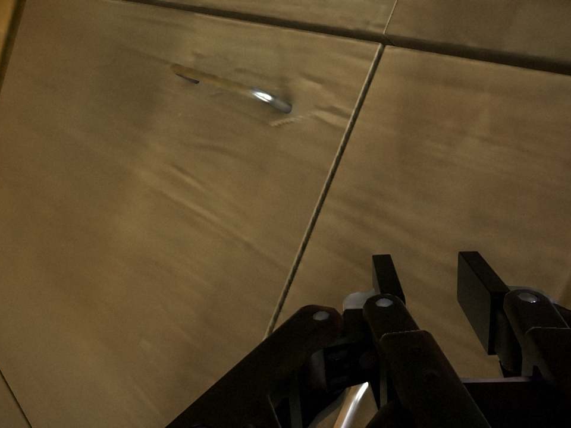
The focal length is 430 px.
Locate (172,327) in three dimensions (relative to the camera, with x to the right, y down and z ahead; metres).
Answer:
(-0.085, 0.086, 0.328)

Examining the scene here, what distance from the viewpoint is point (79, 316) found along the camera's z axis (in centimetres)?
41.2

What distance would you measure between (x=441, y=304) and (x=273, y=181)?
131mm

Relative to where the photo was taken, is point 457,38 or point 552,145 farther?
point 457,38

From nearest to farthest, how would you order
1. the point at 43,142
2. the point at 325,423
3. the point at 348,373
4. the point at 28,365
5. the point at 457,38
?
the point at 348,373, the point at 457,38, the point at 325,423, the point at 28,365, the point at 43,142

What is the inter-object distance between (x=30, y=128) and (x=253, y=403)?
55.8 centimetres

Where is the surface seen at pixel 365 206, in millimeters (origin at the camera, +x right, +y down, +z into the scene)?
(45, -4, 238)

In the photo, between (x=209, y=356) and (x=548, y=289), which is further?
(x=209, y=356)

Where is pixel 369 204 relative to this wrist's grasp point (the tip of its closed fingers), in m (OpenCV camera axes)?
(-0.007, -0.029, 0.073)

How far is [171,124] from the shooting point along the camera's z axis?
14.13 inches

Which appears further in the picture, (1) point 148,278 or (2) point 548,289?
(1) point 148,278

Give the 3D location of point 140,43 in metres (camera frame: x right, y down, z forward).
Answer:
(-0.133, -0.157, 0.402)

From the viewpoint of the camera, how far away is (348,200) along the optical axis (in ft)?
0.806

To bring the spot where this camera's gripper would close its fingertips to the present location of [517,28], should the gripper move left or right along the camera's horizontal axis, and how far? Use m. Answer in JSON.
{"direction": "right", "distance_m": 0.057}

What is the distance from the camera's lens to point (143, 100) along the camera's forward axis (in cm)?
38.9

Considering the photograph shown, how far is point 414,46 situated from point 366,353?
0.193m

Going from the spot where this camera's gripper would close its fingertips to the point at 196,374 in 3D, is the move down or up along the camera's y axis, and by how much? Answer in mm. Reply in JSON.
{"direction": "down", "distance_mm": 89}

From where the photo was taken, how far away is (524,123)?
0.629 feet

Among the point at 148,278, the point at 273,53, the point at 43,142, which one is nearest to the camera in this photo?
the point at 273,53

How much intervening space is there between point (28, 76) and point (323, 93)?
459 millimetres

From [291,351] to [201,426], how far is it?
0.027 m

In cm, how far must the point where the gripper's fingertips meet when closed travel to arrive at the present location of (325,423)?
12.4

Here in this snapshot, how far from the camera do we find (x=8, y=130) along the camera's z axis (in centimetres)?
57.5

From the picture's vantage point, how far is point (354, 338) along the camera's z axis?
0.115 meters

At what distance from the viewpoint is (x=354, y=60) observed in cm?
25.3

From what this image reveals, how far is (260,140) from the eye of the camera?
0.294m

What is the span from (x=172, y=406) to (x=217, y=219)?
142 millimetres
